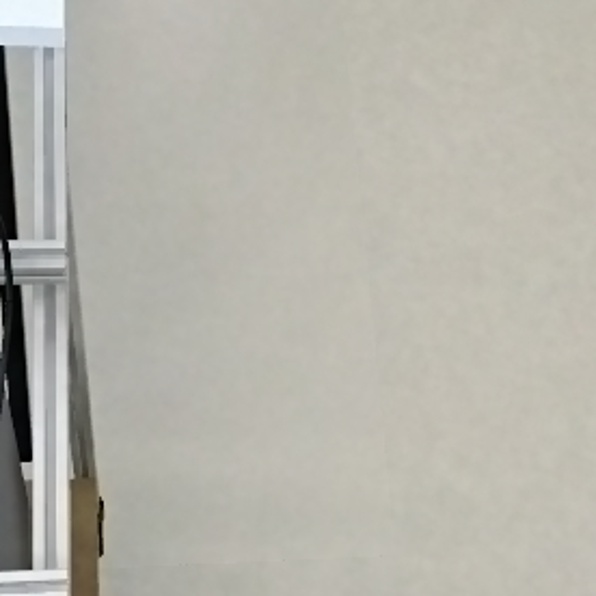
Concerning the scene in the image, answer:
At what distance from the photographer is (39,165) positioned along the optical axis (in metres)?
1.027

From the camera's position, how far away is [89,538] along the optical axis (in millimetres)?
1448

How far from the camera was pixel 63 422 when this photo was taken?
0.942m

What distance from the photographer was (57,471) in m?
0.927

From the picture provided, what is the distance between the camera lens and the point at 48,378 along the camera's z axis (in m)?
0.962

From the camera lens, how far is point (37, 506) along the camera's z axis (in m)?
0.915

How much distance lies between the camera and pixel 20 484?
1.365 metres
